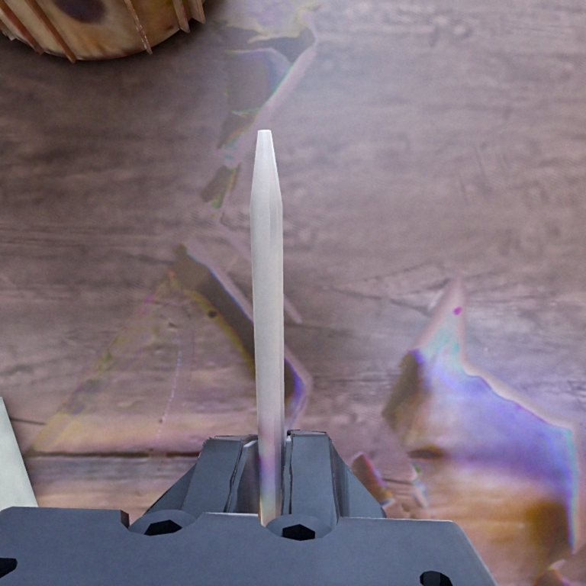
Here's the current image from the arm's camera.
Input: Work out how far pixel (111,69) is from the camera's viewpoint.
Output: ~19.8 cm.
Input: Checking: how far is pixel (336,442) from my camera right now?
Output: ~19.0 cm.
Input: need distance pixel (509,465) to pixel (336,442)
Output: ~7.1 cm.
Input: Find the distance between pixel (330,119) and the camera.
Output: ~20.0 cm.
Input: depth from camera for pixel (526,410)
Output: ~19.4 cm.
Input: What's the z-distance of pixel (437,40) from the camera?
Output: ~20.6 cm.
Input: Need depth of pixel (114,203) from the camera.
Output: ~19.3 cm.
